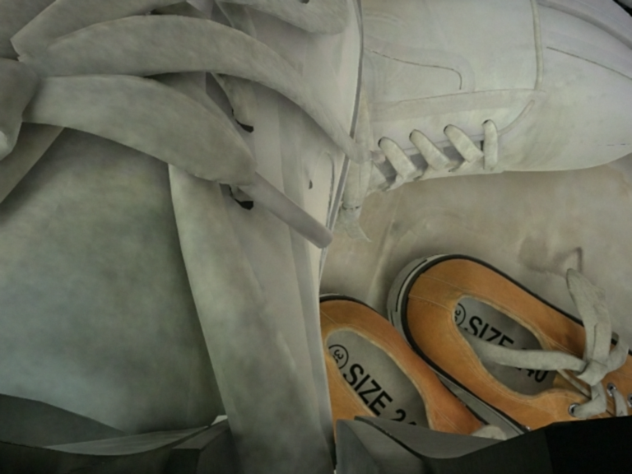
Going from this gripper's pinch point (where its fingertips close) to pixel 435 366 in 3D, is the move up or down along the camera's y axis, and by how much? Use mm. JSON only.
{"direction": "down", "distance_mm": 45}

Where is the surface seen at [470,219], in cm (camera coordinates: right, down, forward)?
(9.2, -1.1, 36.8)

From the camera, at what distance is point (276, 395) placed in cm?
6.2

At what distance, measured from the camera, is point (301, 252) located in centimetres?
8.1

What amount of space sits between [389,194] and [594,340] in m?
0.13

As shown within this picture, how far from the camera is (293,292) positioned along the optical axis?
74mm

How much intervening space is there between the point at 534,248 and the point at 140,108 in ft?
1.15

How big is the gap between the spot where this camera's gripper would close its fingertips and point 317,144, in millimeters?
45

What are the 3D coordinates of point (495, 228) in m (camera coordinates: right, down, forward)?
(0.108, -0.005, 0.372)

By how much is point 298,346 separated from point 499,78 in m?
0.23

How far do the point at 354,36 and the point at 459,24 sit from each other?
12.3cm

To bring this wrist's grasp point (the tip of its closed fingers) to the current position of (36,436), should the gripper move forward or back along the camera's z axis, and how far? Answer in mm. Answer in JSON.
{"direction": "forward", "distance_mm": 39}

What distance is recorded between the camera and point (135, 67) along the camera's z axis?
0.209 feet

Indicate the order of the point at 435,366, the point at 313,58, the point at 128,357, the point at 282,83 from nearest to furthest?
the point at 128,357 → the point at 282,83 → the point at 313,58 → the point at 435,366

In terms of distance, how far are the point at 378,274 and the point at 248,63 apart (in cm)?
28.6

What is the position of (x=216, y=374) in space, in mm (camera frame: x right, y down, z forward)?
(-10, 14, 63)

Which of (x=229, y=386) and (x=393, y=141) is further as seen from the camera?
(x=393, y=141)

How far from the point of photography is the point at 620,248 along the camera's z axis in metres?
0.39

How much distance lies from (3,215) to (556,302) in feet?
1.20

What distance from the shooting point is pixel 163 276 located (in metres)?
0.07

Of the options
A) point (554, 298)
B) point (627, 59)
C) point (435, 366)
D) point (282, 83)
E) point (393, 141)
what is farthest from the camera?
point (554, 298)

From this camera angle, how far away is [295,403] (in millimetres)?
64

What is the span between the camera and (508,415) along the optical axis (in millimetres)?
341

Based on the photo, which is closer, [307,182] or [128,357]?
[128,357]

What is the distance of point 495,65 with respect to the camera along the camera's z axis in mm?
264

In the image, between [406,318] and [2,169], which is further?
[406,318]

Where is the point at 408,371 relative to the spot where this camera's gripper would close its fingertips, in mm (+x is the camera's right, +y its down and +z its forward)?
(48, 41, 209)
